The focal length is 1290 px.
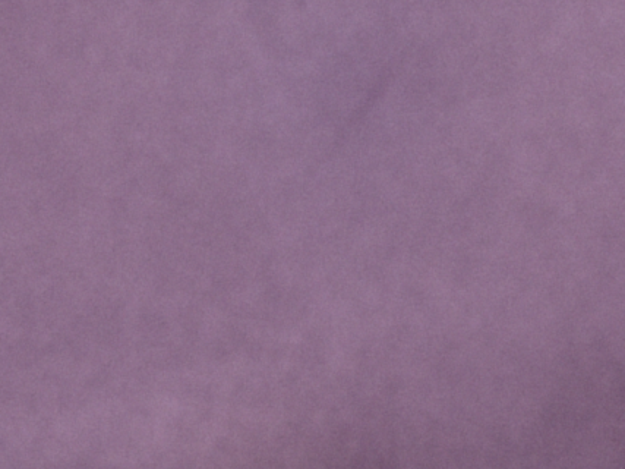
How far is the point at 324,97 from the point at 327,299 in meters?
0.010

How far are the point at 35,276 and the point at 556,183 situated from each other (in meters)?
0.027

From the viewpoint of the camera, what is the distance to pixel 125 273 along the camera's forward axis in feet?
0.216

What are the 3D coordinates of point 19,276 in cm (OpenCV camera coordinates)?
(-1.5, 0.2, 6.6)

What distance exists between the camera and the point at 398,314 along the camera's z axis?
0.066 meters

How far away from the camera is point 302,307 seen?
6.6 cm

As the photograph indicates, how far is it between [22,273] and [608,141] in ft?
0.100

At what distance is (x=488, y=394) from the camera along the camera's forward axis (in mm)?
66

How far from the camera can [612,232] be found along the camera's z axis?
6.5 cm

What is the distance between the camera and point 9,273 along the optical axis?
0.066 metres

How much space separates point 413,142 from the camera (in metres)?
0.065

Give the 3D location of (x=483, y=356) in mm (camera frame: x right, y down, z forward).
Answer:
(9, 6, 66)

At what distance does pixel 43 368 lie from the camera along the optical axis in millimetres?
66

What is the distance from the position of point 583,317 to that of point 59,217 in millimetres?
27

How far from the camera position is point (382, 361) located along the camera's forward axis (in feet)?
0.216

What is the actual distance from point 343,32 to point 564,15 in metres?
0.011

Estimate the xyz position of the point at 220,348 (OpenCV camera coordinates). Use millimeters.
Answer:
(-5, 6, 66)

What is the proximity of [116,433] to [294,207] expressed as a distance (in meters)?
0.015
